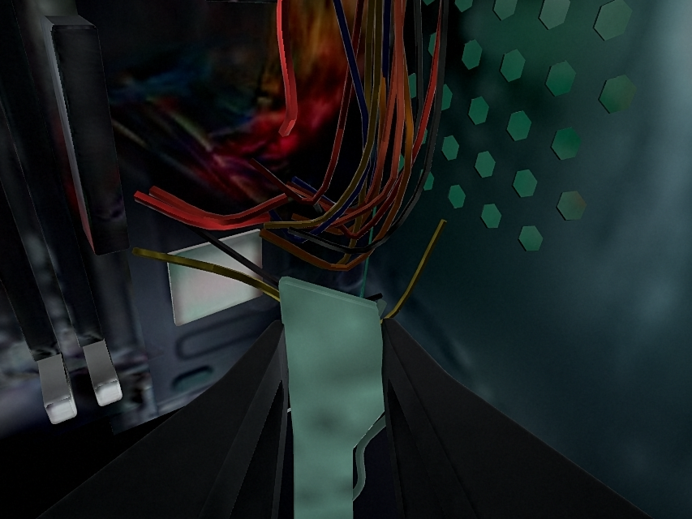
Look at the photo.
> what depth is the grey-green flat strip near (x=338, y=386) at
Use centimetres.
12.0 centimetres.
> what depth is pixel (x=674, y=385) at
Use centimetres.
11.9 centimetres.
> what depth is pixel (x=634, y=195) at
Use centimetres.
11.5 centimetres.
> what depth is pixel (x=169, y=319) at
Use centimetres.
17.2 centimetres.
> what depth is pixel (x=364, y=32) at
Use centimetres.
15.8 centimetres.
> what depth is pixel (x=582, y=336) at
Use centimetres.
13.6 centimetres.
